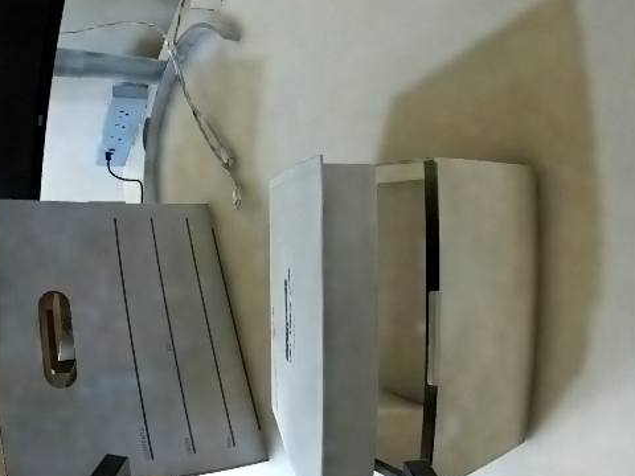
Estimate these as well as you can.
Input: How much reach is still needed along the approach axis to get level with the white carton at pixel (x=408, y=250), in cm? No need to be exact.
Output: About 15 cm along the axis.
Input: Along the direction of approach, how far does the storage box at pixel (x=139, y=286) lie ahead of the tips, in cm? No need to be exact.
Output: Approx. 36 cm.
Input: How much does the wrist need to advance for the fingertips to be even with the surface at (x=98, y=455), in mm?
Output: The surface at (x=98, y=455) is 260 mm ahead.
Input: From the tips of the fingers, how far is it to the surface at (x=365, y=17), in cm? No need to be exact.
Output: 30 cm in a straight line.
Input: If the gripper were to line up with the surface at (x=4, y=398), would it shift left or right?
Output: Left, no doubt.
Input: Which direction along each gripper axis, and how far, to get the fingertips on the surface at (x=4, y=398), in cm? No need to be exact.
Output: Move the gripper 25 cm left, 8 cm down and 24 cm forward.
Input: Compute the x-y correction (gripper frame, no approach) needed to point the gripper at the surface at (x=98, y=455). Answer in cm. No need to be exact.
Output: The sideways and vertical offset from the gripper's axis to the surface at (x=98, y=455) is 17 cm left and 13 cm down.
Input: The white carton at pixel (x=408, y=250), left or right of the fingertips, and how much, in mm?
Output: 84 mm right, roughly.
